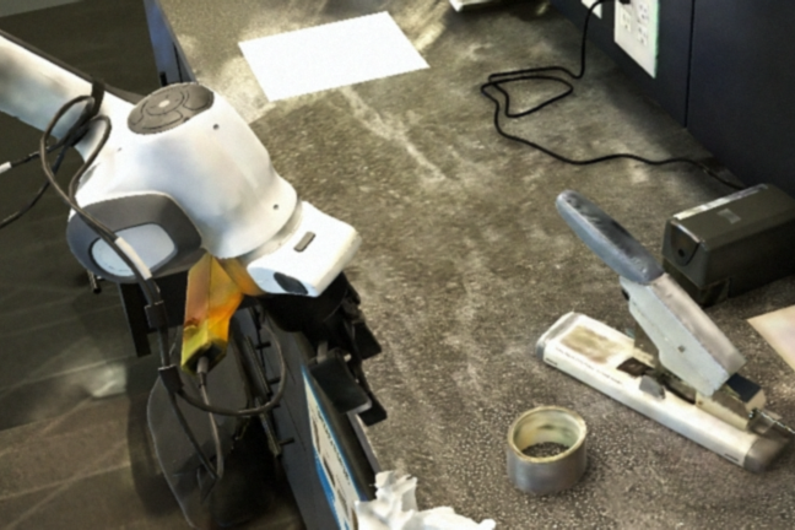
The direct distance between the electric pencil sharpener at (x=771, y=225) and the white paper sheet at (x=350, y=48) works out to 0.88 metres.
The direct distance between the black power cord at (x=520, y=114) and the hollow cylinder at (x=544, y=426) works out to 0.69 metres.
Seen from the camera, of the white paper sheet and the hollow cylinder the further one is the white paper sheet.
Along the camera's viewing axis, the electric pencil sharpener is 1.57 metres out.
